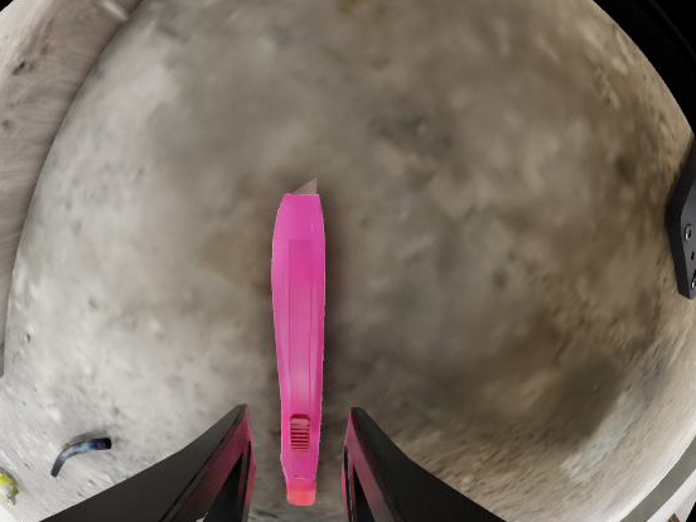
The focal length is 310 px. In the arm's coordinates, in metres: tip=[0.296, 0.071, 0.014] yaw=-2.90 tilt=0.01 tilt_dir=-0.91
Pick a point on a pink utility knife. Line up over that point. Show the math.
Pink utility knife: pixel (299, 378)
Spot straight below the gripper: (298, 402)
Gap right in the picture ≈ 0.001 m
Gap up in the picture ≈ 0.011 m
Picture right, in the arm's axes = (cos(yaw), sin(yaw)) = (cos(-2.90), sin(-2.90)) = (-0.971, -0.239)
Picture up, in the arm's axes = (-sin(yaw), cos(yaw)) = (0.239, -0.971)
Move = gap right × picture right + gap up × picture up = 0.001 × (-0.971, -0.239) + 0.011 × (0.239, -0.971) = (0.002, -0.011) m
Goal = tip + move = (0.296, 0.071) + (0.002, -0.011) = (0.298, 0.060) m
Distance to move = √(0.002² + (-0.011)²) = 0.011 m
Lined up before the move (within 0.02 m)? 0.011 < 0.02, so yes
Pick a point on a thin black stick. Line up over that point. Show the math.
Thin black stick: pixel (59, 462)
Spot straight below the gripper: (298, 402)
Gap right in the picture ≈ -0.153 m
Gap up in the picture ≈ -0.074 m
Picture right, in the arm's axes = (cos(yaw), sin(yaw)) = (cos(-2.90), sin(-2.90)) = (-0.971, -0.239)
Picture up, in the arm's axes = (-sin(yaw), cos(yaw)) = (0.239, -0.971)
Move = gap right × picture right + gap up × picture up = -0.153 × (-0.971, -0.239) + (-0.074) × (0.239, -0.971) = (0.131, 0.108) m
Goal = tip + move = (0.296, 0.071) + (0.131, 0.108) = (0.427, 0.179) m
Distance to move = √(0.131² + 0.108²) = 0.170 m
Lined up before the move (within 0.02 m)? 0.170 ≥ 0.02, so no
